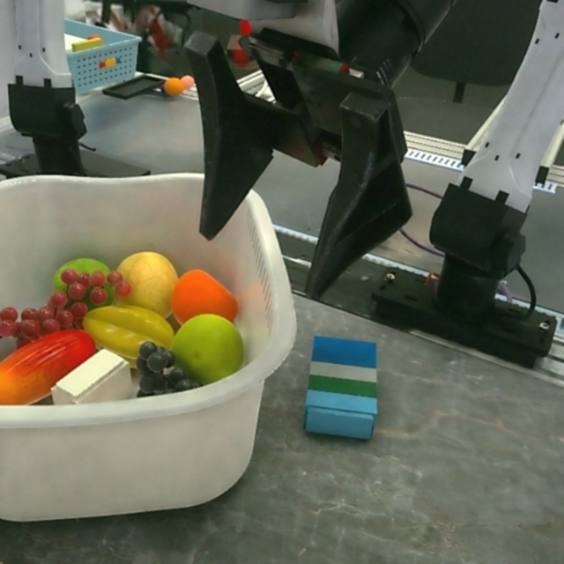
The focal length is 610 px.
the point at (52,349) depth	56 centimetres
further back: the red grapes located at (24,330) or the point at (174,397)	the red grapes located at (24,330)
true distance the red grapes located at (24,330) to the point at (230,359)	20 centimetres
